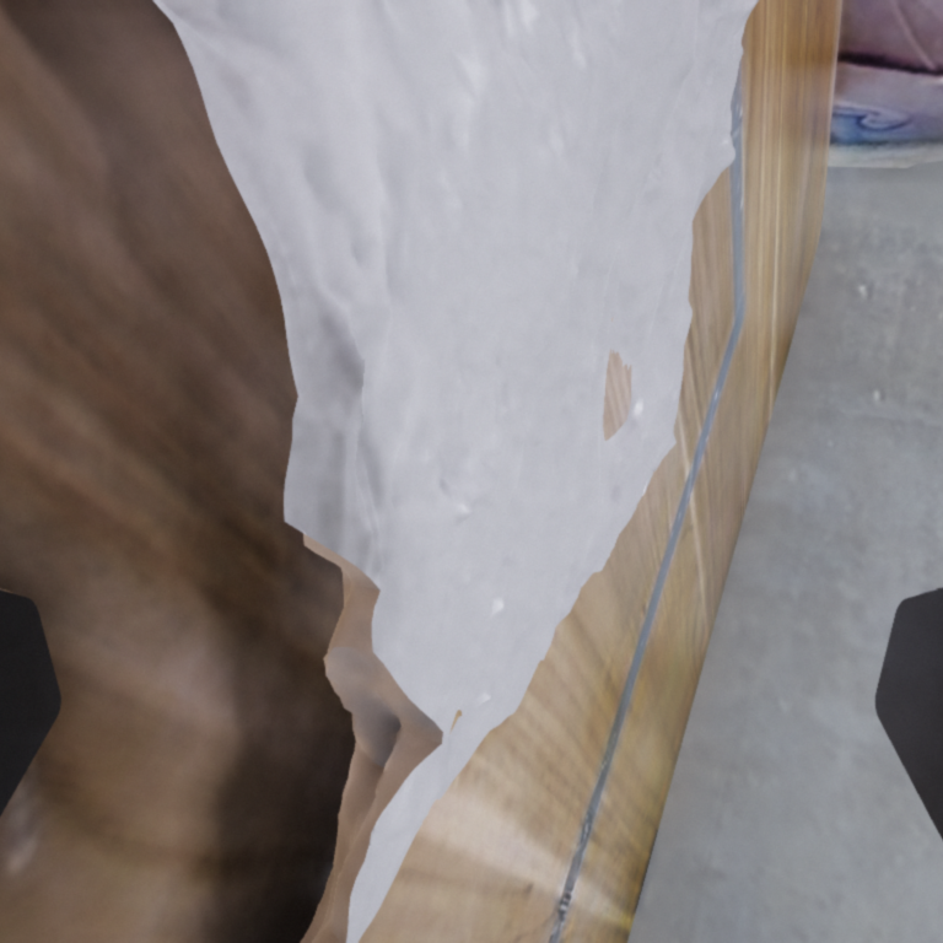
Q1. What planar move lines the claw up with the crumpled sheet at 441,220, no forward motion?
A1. Left 0.5 centimeters, then up 1.8 centimeters

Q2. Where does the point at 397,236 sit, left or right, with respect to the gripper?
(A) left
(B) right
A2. (A) left

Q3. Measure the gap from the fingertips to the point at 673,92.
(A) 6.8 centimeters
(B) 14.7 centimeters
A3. (B) 14.7 centimeters

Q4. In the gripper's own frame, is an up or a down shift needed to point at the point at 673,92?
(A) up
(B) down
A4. (A) up

